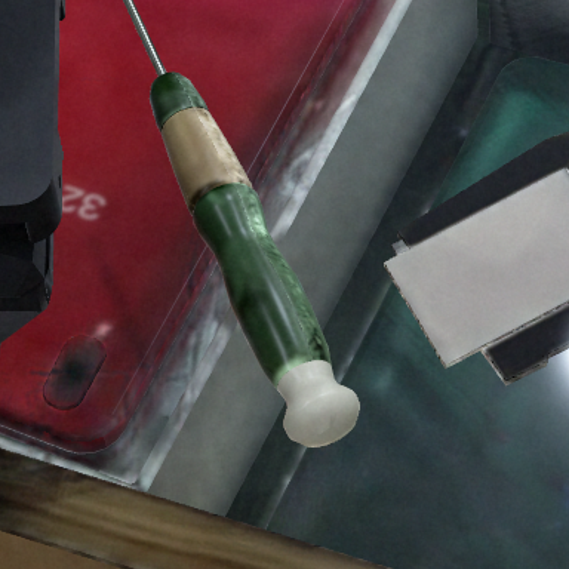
Input: Work out how far the small grey plate at 488,274 is from the camera's viewpoint. Use a full sentence.
Output: From the look of it, the small grey plate at 488,274 is 743 mm from the camera.
Input: what's the real distance the green screwdriver at 286,308 to pixel 271,372
Use a full sentence.
Output: The direct distance between the green screwdriver at 286,308 and pixel 271,372 works out to 13 mm.
Input: Say the depth of the green screwdriver at 286,308. Use a full sentence.
Output: Relative to the camera, the green screwdriver at 286,308 sits at a depth of 729 mm.
Input: Say how far pixel 464,208 is from the small grey plate at 488,274. Use a full sentence.
Output: As the crow flies, pixel 464,208 to the small grey plate at 488,274 is 17 mm.
Input: If I drew a straight line from pixel 426,335 to pixel 215,231, how long would it be? Use a full sentence.
Output: Pixel 215,231 lies at a distance from pixel 426,335 of about 47 mm.
Input: What's the distance to pixel 215,231 from the camera position? Tell me briefly.
Output: The z-distance from the camera to pixel 215,231 is 743 mm.
Input: Check: pixel 45,282 nearer than 1000 mm to camera?
Output: yes
